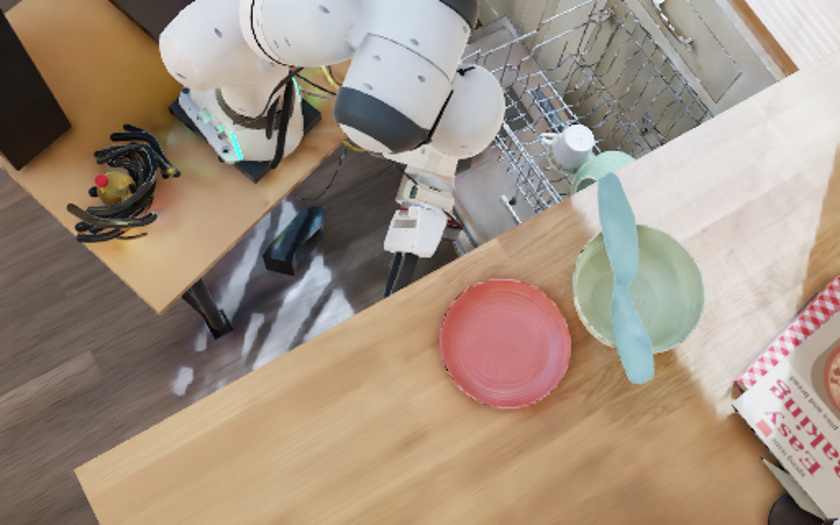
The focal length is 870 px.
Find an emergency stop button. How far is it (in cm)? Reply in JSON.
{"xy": [109, 194], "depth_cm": 142.8}
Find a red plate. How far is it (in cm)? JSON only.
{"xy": [519, 361], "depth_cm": 129.7}
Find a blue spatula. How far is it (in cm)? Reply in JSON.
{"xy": [637, 355], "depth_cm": 120.9}
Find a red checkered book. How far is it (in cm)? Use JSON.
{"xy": [762, 361], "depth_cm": 130.9}
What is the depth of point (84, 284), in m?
2.209
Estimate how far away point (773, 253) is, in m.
1.390
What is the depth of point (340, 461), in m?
1.235
